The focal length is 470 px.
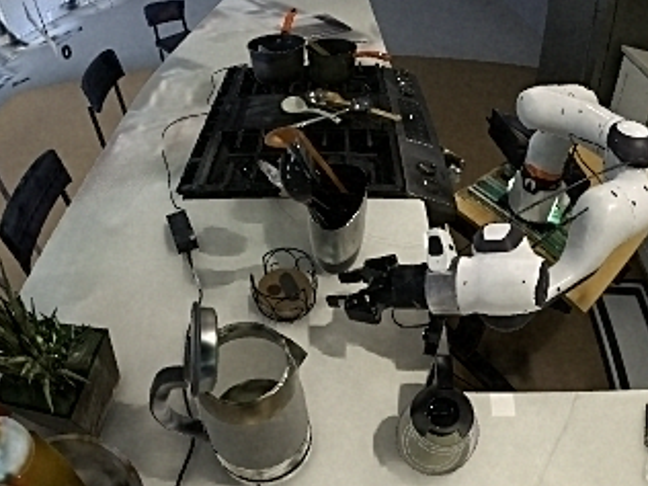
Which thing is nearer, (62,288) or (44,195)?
(62,288)

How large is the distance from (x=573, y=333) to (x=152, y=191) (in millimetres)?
1826

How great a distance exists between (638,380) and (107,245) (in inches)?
83.76

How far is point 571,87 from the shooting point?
3.507ft

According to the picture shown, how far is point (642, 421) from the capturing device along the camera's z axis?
0.699m

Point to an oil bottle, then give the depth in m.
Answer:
(44, 482), 0.498 m

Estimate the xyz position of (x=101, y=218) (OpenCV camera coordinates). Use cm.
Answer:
(-55.7, -7.2, 110.1)

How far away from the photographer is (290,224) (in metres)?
1.059

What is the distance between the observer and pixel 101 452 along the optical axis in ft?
1.917

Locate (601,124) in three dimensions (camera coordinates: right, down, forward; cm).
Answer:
(63.0, -27.5, 92.5)

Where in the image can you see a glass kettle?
(265, 413)

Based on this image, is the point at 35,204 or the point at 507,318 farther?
the point at 35,204

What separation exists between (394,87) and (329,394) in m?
1.128

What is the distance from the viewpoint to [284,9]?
2.283 m

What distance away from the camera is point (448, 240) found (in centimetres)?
71.8

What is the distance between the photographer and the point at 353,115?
1.361m

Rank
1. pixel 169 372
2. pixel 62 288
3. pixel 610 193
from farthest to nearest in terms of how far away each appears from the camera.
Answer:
pixel 62 288 → pixel 610 193 → pixel 169 372

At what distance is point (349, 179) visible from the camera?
1010 mm

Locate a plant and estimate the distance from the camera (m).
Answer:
[56,394], 0.583 m

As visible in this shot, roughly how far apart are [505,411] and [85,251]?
96.0cm
